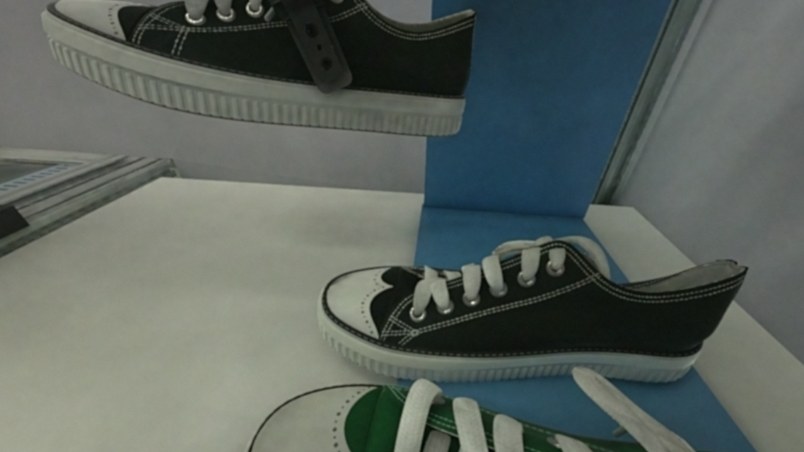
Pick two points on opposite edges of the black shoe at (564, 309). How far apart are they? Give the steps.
Actual size ≈ 23.7 cm
Endpoints: (317, 309), (727, 309)
Apparent size = 727 − 317 = 410 px
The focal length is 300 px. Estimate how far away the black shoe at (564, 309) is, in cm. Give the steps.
Distance from the camera = focal length × actual size / apparent size = 300 × 23.7 / 410 = 17.3 cm
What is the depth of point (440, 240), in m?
0.322
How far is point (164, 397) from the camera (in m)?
0.190
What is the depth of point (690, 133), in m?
0.352
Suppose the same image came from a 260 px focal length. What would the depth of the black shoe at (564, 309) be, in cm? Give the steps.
Distance from the camera = focal length × actual size / apparent size = 260 × 23.7 / 410 = 15.0 cm
